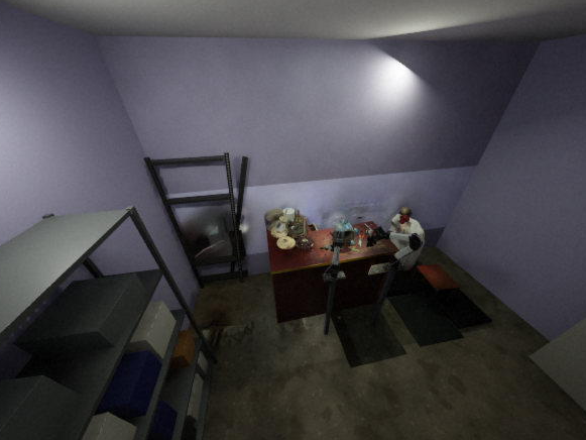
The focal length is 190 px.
quick check: point x=300, y=300 or point x=116, y=309 closer to cam?
(A) point x=300, y=300
(B) point x=116, y=309
=> B
need distance the blue electric motor housing seen at x=348, y=236 to point x=394, y=361
(A) 0.97 metres
(B) 1.47 metres
=> B
Does the camera see point x=471, y=340 from a shorter distance than point x=377, y=398?
(A) Yes
(B) No
=> B
depth of point x=317, y=416
(A) 2.55 metres
(B) 3.65 metres
(C) 1.78 metres
=> C
Point x=317, y=416 is how far from point x=471, y=340?
(A) 2.02 metres
(B) 4.33 metres
=> A
How far off is the blue electric motor housing seen at x=348, y=236 from whoever took this picture?
(A) 3.76 metres
(B) 2.22 metres
=> B
depth from camera for point x=351, y=343
(A) 2.30 metres
(B) 4.72 metres
(C) 9.69 metres
=> A
quick q: point x=394, y=361 under 1 metre from the cam?
(A) Yes
(B) No
=> B
